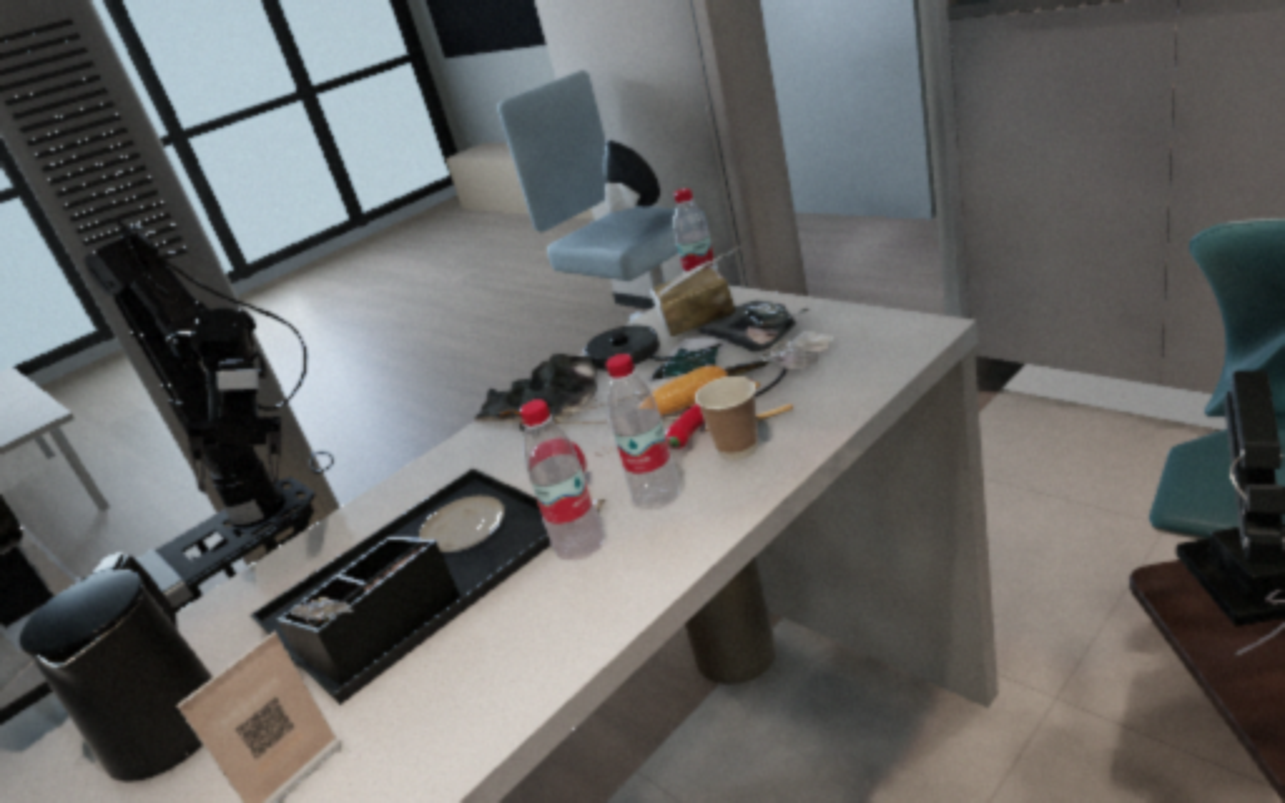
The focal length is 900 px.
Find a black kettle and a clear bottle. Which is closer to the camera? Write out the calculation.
Black kettle: pixel (116, 656), depth ≈ 88.8 cm
Clear bottle: pixel (636, 425), depth ≈ 108.0 cm
Compare the depths: 88.8 < 108.0
Answer: black kettle
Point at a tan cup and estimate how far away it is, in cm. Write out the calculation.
Position in the image: (729, 400)
Opposite edges: (724, 377), (729, 459)
Size in pixels = √((729 - 724)² + (459 - 377)²) = 82 px
Actual size ≈ 11.1 cm
Distance = focal length × actual size / size in pixels = 900 × 11.1 / 82 = 121.8 cm
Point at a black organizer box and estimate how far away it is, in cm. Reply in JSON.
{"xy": [410, 611], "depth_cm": 101.9}
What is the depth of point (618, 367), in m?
1.059
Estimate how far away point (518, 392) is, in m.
1.466
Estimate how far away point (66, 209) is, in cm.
209.8
